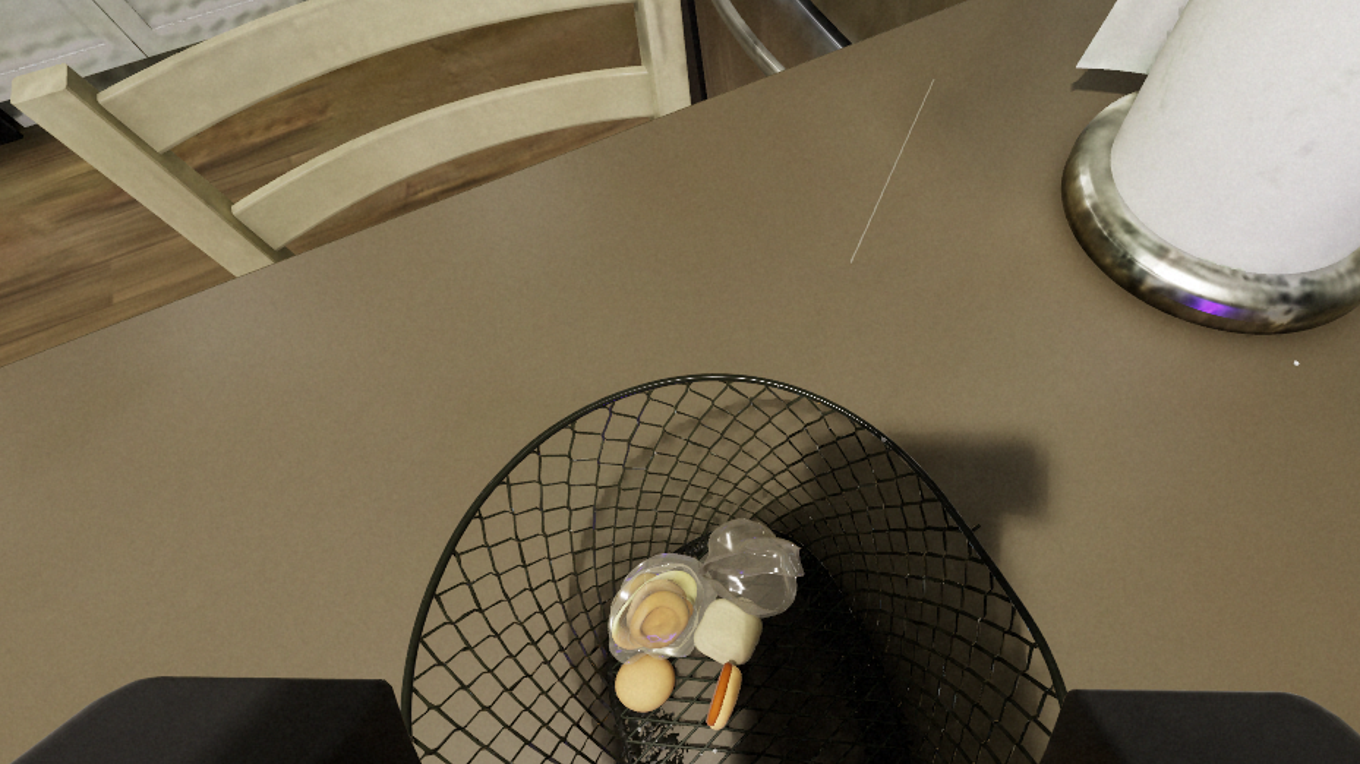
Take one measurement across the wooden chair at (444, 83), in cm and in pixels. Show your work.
Actual span ≈ 42.8 cm
Edges: (111, 181), (681, 15)
Span in pixels = √((681 - 111)² + (181 - 15)²) = 594 px
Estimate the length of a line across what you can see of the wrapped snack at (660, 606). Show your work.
Actual span ≈ 4.9 cm
Edges: (635, 661), (685, 554)
Span in pixels = √((685 - 635)² + (661 - 554)²) = 118 px
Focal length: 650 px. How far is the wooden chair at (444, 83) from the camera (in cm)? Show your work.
Distance = focal length × actual span / span in pixels = 650 × 42.8 / 594 = 46.8 cm
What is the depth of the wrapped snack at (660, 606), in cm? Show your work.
Distance = focal length × actual span / span in pixels = 650 × 4.9 / 118 = 27.0 cm
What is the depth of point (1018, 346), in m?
0.352
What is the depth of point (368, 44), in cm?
50.4
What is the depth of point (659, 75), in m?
0.564
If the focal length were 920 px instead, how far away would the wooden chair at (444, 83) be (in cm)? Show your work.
Distance = focal length × actual span / span in pixels = 920 × 42.8 / 594 = 66.3 cm
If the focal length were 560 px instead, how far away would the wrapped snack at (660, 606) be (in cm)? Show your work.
Distance = focal length × actual span / span in pixels = 560 × 4.9 / 118 = 23.3 cm
